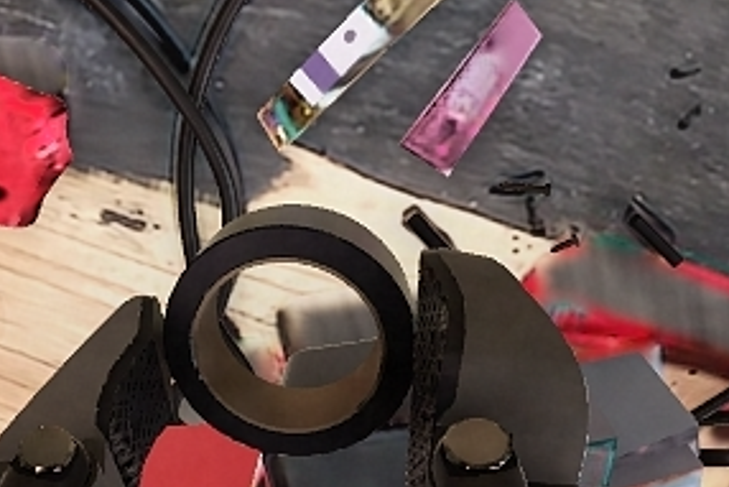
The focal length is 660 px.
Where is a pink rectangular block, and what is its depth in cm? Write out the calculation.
Position in the image: (475, 72)
Edges: (423, 160), (523, 10)
Size in pixels = √((523 - 423)² + (160 - 10)²) = 180 px
True size ≈ 6.4 cm
Distance from the camera = focal length · true size / size in pixels = 660 · 6.4 / 180 = 23.5 cm
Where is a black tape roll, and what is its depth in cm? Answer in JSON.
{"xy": [337, 427], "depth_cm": 12.1}
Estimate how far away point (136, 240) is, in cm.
25.2
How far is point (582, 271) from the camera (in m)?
0.253
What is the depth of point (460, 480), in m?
0.066
